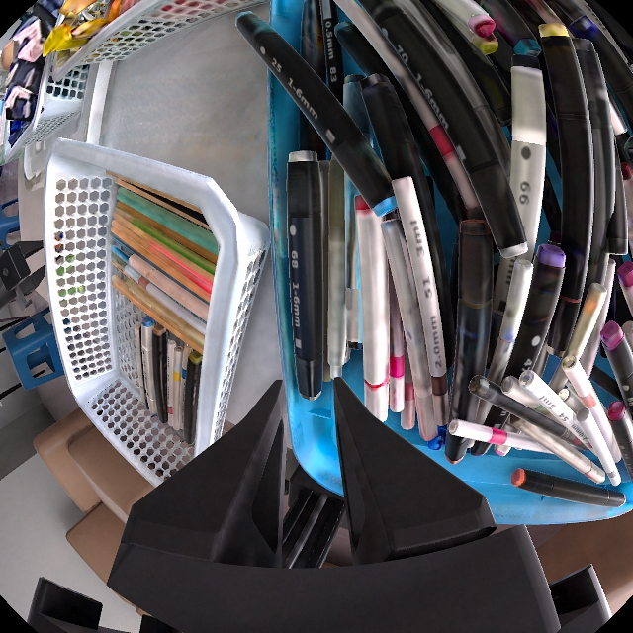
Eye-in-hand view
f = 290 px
the thick black marker at pixel [305, 226] camera distance ... 5.6 inches
greater camera distance (pixel [89, 276], pixel [144, 483]) ... pixel [144, 483]
the white basket at pixel [234, 270] z distance from camera ... 4.4 inches
farther of pixel [326, 251] and the white marker at pixel [373, 288] ... pixel [326, 251]
additional distance pixel [192, 109] beyond pixel [271, 184] ... 1.0 inches
pixel [176, 220] depth estimate ... 7.9 inches
